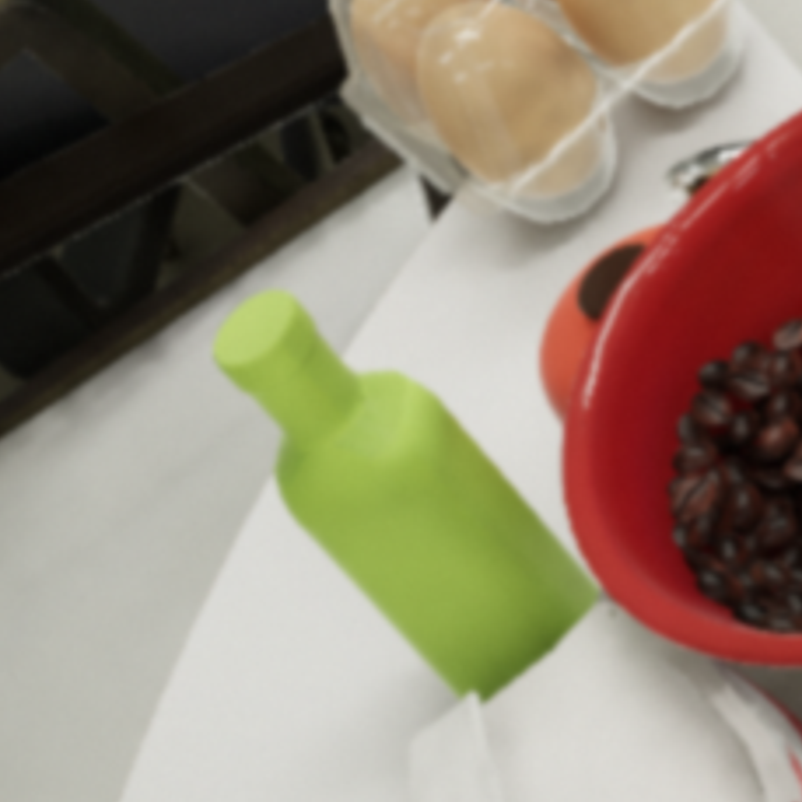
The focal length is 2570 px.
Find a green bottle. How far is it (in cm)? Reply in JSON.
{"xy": [523, 586], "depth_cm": 56.6}
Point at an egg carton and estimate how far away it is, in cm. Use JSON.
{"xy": [576, 15], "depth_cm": 67.7}
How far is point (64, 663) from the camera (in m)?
1.33
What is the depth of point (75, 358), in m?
1.43
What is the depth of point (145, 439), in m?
1.38
